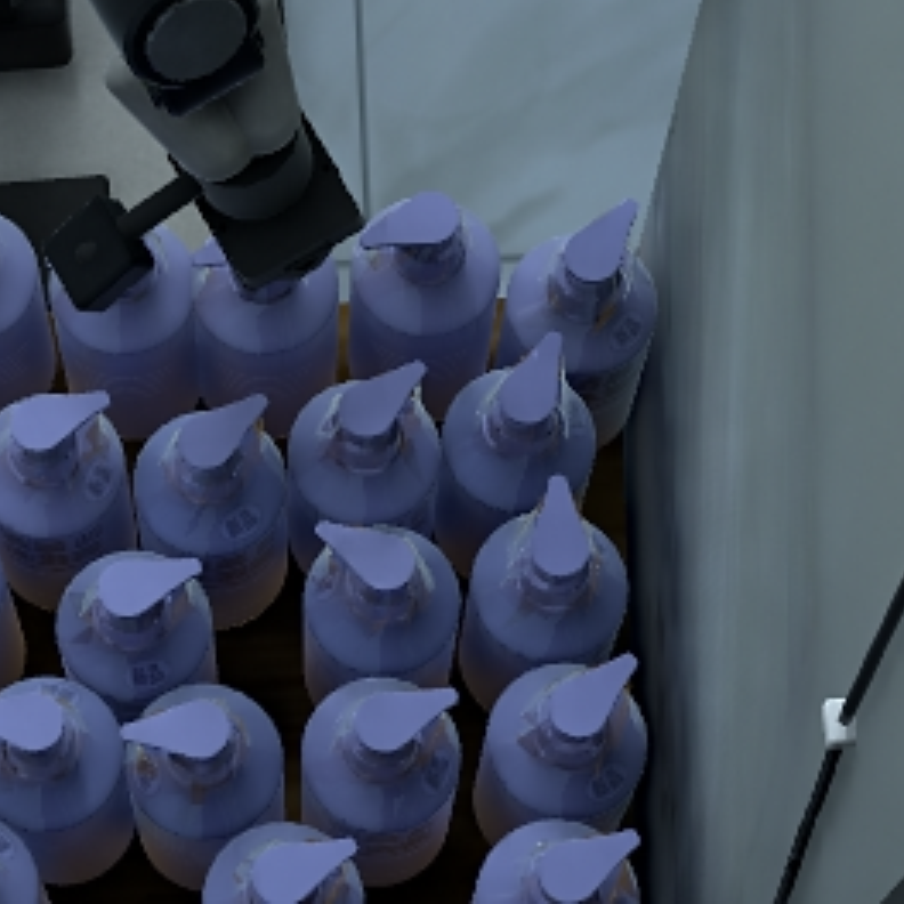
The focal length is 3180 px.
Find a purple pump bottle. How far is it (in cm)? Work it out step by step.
Position in the image: (546, 751)
Opposite edges: (480, 759), (646, 739)
Span in pixels = √((646 - 480)² + (759 - 739)²) = 167 px
True span ≈ 8.5 cm
Distance = focal length × true span / span in pixels = 3180 × 8.5 / 167 = 161.9 cm
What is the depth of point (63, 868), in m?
1.701
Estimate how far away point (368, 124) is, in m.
2.590
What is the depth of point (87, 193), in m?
2.359
